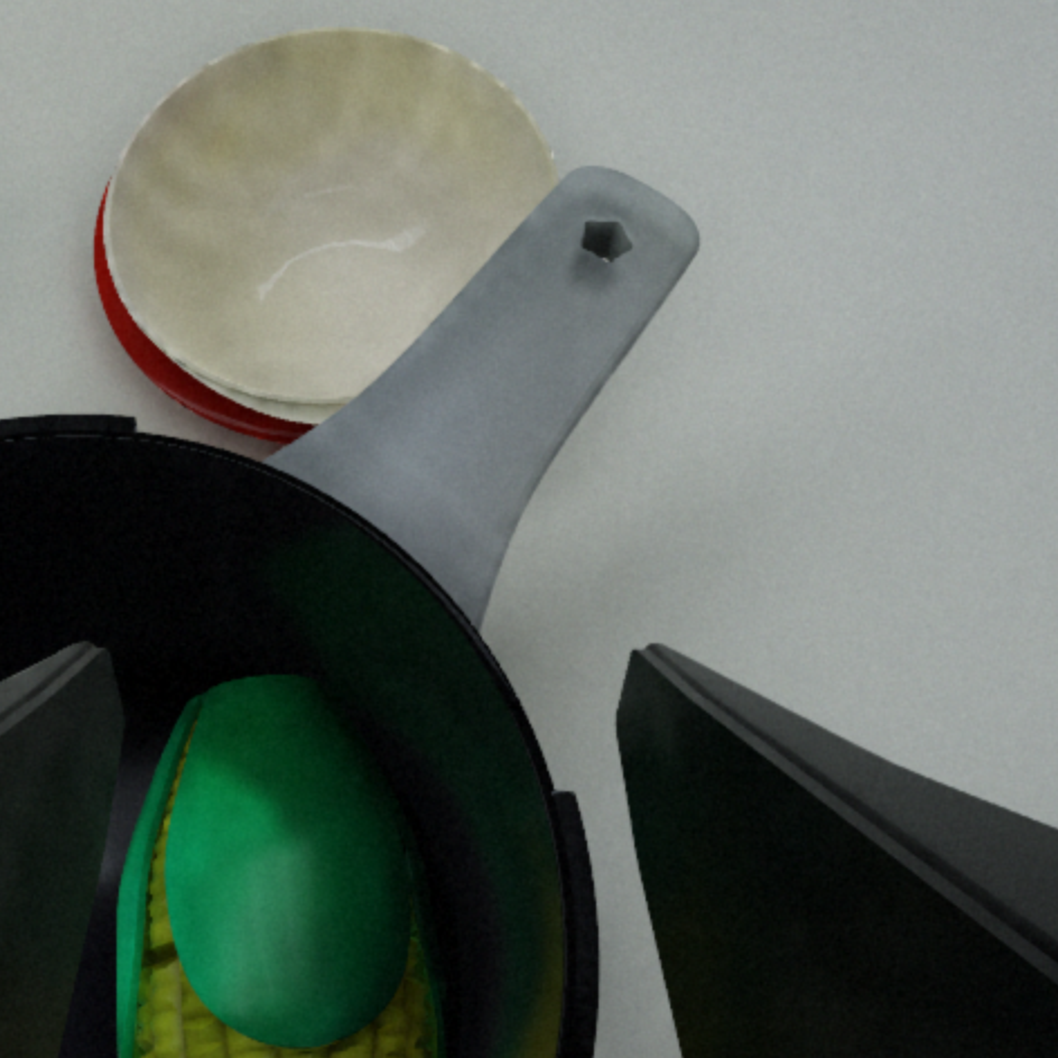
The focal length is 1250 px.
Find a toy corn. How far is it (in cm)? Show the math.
Pixel: (243, 870)
Edge pixels: (117, 923), (434, 923)
Size in the image = 434 - 117 = 317 px
True size ≈ 4.4 cm
Depth = focal length * true size / size in the image = 1250 * 4.4 / 317 = 17.4 cm
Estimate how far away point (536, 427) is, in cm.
16.5
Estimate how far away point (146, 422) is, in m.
0.248
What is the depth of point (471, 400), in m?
0.167
